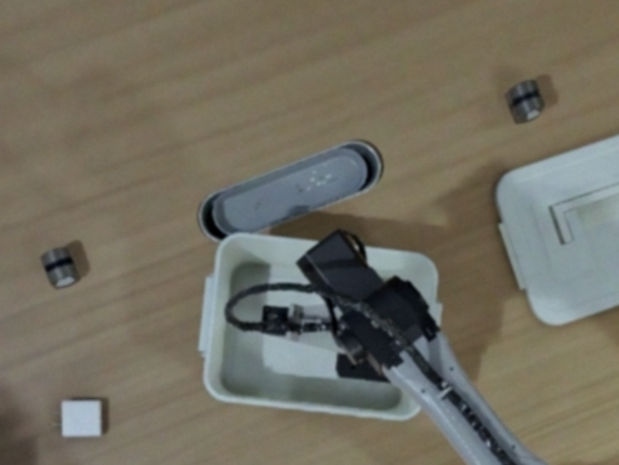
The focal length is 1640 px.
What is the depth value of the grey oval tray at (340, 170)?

196 centimeters.

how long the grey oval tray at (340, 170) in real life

23 centimeters.

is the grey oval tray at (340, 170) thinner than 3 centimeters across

No.

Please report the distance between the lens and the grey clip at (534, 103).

190 centimeters.

